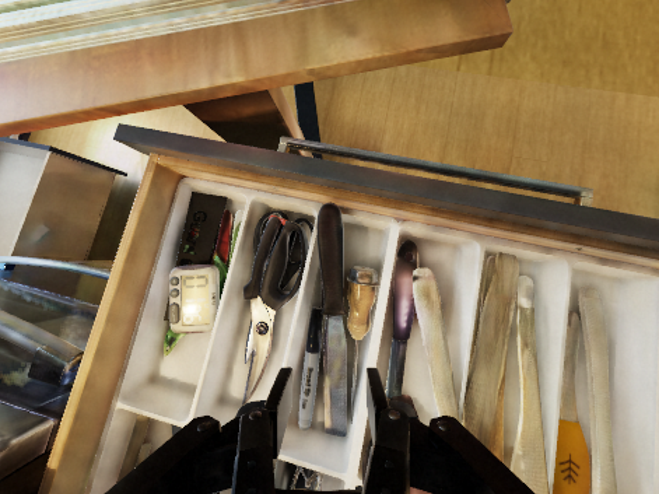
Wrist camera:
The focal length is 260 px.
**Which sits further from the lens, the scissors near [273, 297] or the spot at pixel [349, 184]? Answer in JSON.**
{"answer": "scissors near [273, 297]"}

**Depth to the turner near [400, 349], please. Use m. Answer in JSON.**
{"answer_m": 0.337}

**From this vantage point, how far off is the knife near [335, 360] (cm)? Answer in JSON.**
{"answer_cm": 33.4}

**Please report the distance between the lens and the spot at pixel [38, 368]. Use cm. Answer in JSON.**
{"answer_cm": 37.7}

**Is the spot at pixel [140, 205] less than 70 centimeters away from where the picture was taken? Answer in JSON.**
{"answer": true}

